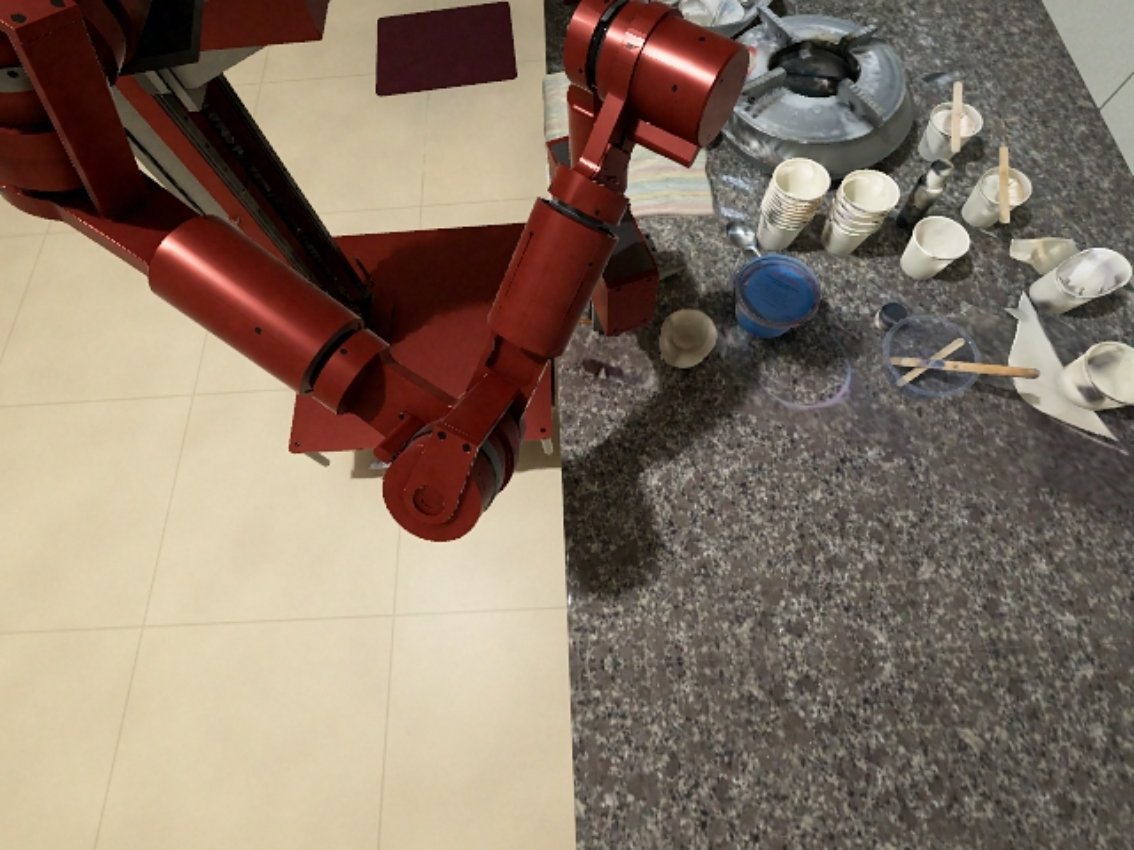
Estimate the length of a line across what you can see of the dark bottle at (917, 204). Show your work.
Real size ≈ 5.7 cm
Endpoints: (901, 228), (929, 187)
Size in the image = √((929 - 901)² + (228 - 187)²) = 50 px
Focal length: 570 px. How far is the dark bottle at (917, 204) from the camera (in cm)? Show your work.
Distance = focal length × real size / size in the image = 570 × 5.7 / 50 = 65.0 cm
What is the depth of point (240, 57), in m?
0.624
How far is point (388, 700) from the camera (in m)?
1.249
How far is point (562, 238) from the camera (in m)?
0.348
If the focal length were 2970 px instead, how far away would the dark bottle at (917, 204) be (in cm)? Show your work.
Distance = focal length × real size / size in the image = 2970 × 5.7 / 50 = 338.6 cm
